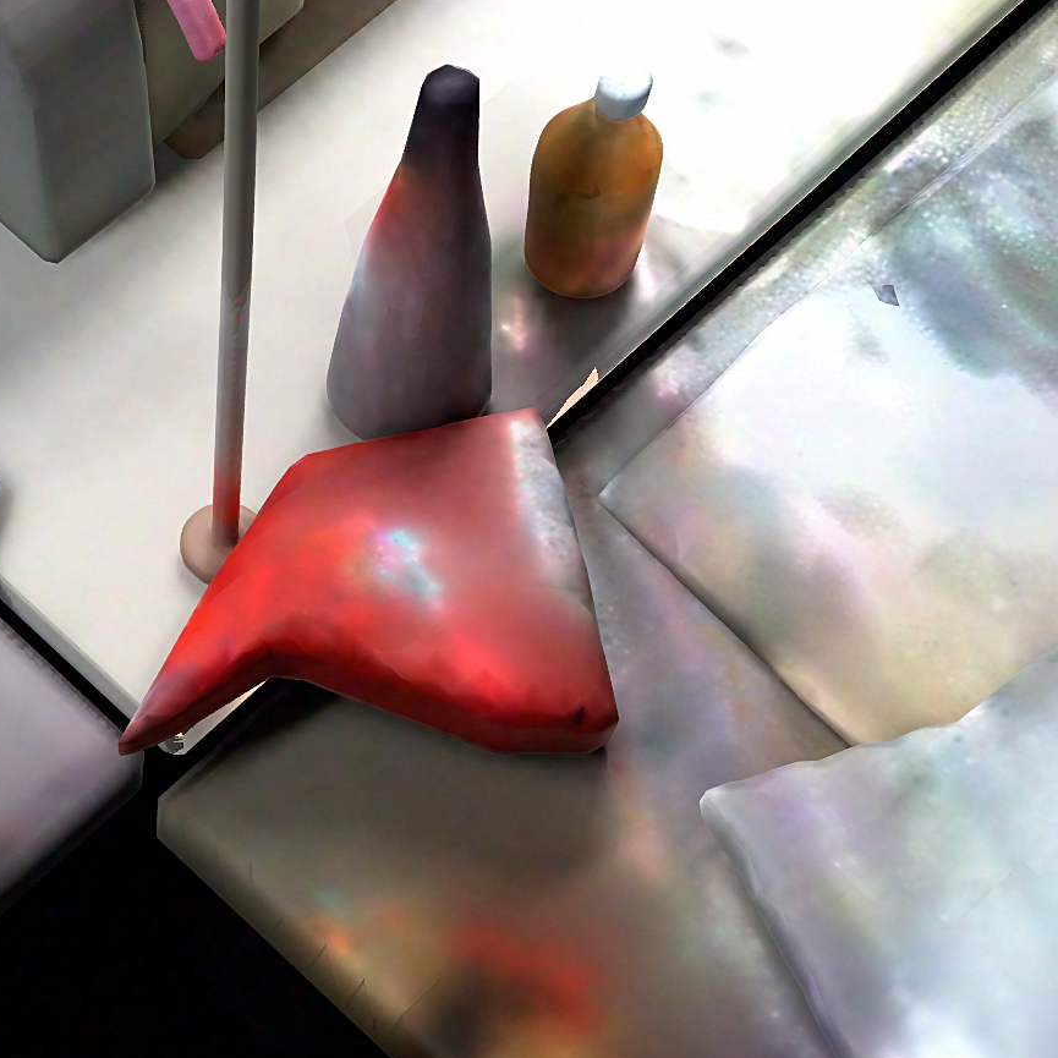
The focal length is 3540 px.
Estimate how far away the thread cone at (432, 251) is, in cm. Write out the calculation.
True size ~ 7.5 cm
Opposite edges: (359, 251), (491, 251)
Size in pixels = 491 - 359 = 132 px
Distance = focal length * true size / size in pixels = 3540 * 7.5 / 132 = 201.1 cm
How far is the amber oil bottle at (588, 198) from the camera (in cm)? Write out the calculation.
True size ~ 7.5 cm
Opposite edges: (529, 185), (650, 213)
Size in pixels = sqrt((650 - 529)**2 + (213 - 185)**2) = 124 px
Distance = focal length * true size / size in pixels = 3540 * 7.5 / 124 = 214.1 cm
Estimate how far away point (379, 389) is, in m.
2.064
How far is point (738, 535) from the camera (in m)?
2.122
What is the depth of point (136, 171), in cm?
216.9
